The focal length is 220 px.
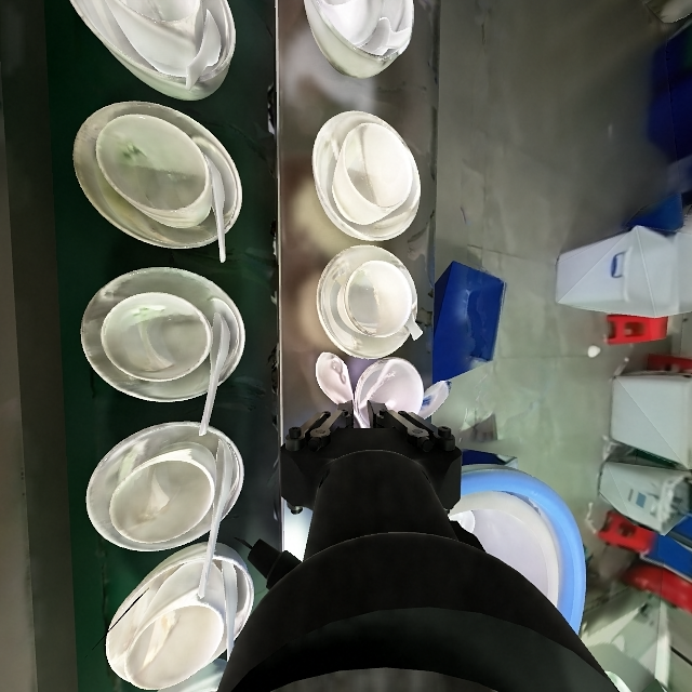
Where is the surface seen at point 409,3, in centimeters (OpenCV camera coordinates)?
(6.2, -33.4, 22.0)

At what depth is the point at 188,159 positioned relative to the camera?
20.1 cm

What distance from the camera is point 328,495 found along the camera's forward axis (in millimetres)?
75

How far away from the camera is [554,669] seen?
30mm

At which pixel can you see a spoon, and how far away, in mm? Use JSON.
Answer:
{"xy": [221, 356], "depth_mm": 208}

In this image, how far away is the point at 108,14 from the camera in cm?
19.0

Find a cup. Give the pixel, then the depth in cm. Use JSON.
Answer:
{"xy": [370, 164], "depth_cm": 23.0}

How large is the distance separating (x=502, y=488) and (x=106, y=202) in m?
0.417

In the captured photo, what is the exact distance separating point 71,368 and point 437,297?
1.318 meters

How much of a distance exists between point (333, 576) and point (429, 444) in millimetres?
88

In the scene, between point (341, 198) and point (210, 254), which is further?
point (210, 254)

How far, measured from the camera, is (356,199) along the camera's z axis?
0.641ft

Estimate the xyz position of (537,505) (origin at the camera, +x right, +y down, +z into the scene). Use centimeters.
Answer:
(20.3, 16.8, 23.7)

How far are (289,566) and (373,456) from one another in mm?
40

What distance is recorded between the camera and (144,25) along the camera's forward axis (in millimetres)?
169

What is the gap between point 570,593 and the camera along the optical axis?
0.256m

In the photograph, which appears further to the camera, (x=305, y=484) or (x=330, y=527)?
(x=305, y=484)

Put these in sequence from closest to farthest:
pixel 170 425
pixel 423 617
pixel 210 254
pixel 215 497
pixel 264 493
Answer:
pixel 423 617 → pixel 170 425 → pixel 215 497 → pixel 210 254 → pixel 264 493

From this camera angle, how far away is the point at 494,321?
1.308m
